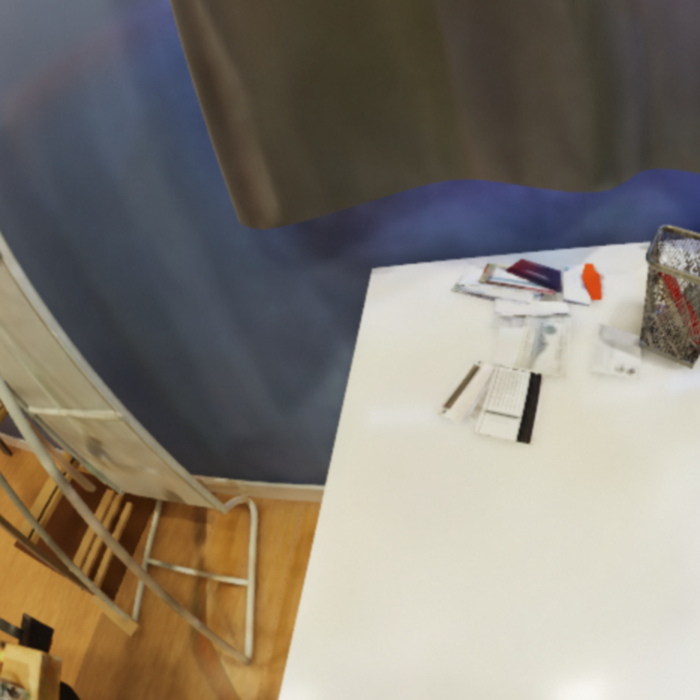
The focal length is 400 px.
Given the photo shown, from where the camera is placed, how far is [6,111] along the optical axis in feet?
1.562

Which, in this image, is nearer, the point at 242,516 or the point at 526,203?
the point at 526,203

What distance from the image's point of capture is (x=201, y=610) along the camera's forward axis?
90.4cm

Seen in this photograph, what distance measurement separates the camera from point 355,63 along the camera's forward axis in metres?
0.348

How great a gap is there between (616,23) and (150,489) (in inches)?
49.07

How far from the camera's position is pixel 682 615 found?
16.4 centimetres

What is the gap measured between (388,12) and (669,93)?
36.9 cm

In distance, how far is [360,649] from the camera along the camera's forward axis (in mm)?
222

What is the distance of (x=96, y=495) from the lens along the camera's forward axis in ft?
4.135

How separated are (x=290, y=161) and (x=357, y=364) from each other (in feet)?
0.766

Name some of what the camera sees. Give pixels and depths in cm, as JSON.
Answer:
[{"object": "printed sheet", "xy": [540, 355], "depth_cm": 38.2}, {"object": "framed panel", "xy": [56, 382], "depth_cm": 62.3}, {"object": "plastic card", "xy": [502, 403], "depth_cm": 35.1}]

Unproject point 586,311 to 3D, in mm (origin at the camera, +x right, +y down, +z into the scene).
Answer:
(280, -39, 417)

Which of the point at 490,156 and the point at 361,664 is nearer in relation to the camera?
the point at 361,664

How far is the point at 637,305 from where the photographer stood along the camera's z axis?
0.399 m

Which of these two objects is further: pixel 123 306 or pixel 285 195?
pixel 123 306

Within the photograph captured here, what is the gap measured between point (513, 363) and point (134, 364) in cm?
83.6

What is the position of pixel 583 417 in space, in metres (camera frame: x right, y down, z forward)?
(0.208, 0.066, 0.317)

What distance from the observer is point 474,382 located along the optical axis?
38.1cm
